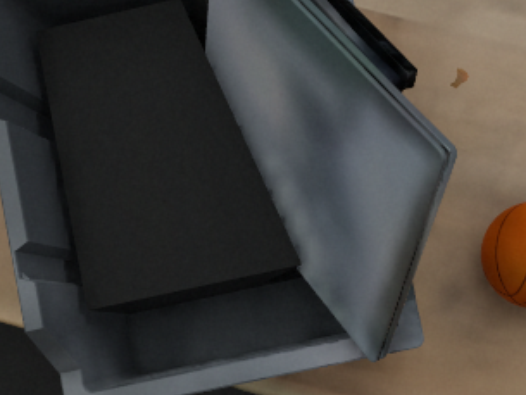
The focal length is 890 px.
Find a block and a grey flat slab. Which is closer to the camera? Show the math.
Block: pixel (125, 156), depth ≈ 68.8 cm
Grey flat slab: pixel (344, 118), depth ≈ 56.8 cm
Depths: 56.8 < 68.8
Answer: grey flat slab
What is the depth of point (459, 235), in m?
0.781
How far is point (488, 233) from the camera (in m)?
0.725
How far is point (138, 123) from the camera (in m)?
0.689
